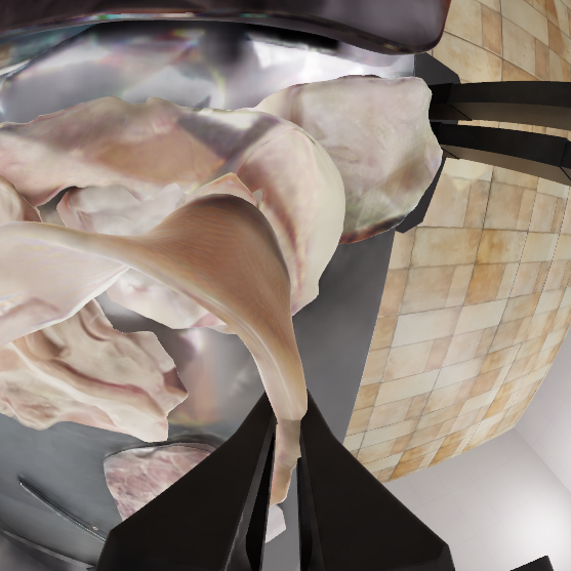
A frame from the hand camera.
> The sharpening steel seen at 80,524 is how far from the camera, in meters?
0.323 m
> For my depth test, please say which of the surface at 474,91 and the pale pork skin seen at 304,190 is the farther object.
the surface at 474,91
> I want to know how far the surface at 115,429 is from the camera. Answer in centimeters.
24.5 cm
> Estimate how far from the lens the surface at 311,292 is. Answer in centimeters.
22.0 cm
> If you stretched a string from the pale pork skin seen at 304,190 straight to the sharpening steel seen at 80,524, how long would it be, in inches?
21.7 in
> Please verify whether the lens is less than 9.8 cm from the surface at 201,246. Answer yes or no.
yes
